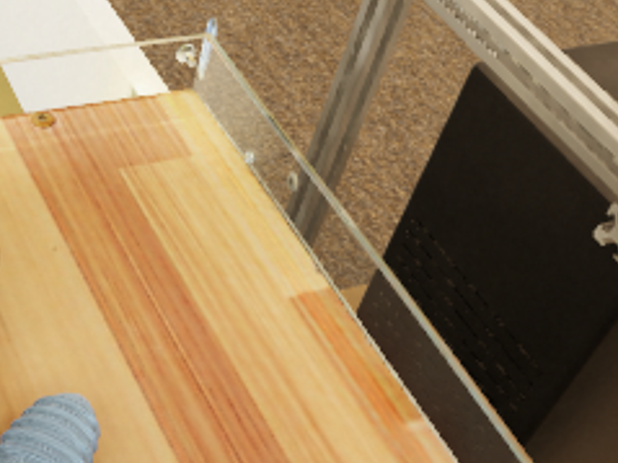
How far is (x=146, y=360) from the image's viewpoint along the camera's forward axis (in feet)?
1.015

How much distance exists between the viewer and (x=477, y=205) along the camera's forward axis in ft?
2.161

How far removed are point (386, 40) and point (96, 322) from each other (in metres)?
0.372

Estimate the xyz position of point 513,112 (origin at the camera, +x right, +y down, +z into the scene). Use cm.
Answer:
(11.2, -6.6, 62.0)

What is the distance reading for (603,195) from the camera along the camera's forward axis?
1.907 ft

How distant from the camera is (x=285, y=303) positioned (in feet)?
1.119

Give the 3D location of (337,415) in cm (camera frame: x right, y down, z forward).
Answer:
(0.8, 5.3, 31.6)

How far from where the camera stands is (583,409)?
2.217ft

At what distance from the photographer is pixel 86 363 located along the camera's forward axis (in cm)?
30.2

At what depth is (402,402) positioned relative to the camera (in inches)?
12.85

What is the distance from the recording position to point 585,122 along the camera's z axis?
46.8 cm

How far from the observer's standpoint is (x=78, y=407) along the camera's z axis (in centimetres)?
27.6

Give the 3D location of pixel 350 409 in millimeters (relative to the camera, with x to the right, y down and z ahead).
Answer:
(11, 51, 319)

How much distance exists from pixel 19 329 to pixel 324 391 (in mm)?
90
